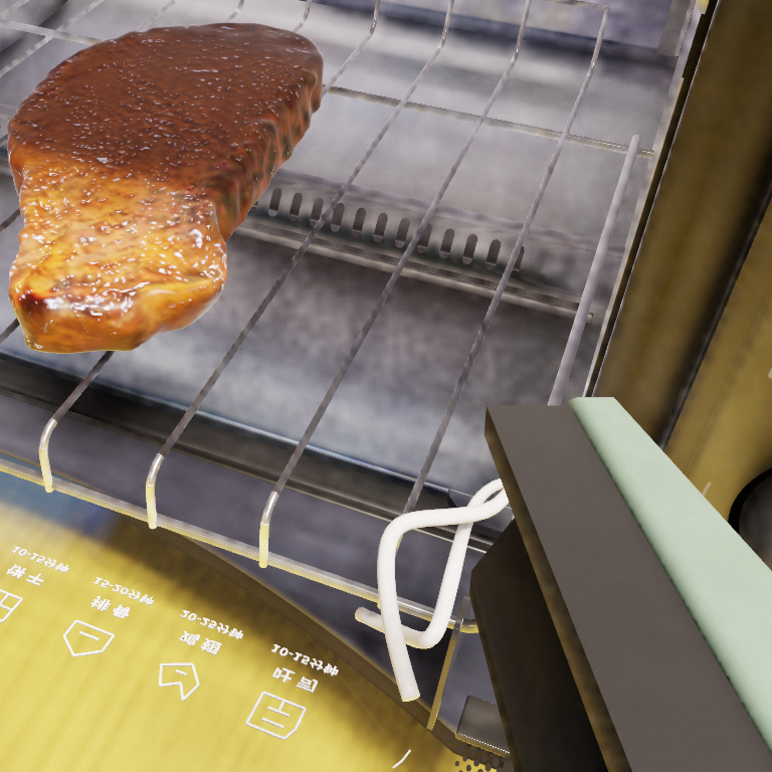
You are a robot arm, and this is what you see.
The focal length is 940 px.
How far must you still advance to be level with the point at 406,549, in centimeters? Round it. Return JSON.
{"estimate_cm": 8}
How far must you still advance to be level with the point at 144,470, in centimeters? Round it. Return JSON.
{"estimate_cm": 10}
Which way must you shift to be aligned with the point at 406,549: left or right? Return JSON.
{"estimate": "right"}
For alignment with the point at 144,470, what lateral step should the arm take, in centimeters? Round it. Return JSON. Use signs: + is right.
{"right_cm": -2}
